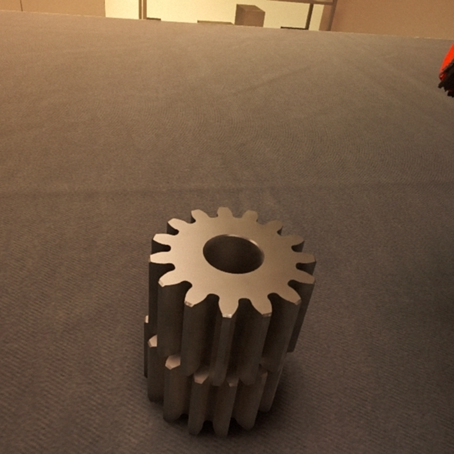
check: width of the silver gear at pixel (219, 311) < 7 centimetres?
yes
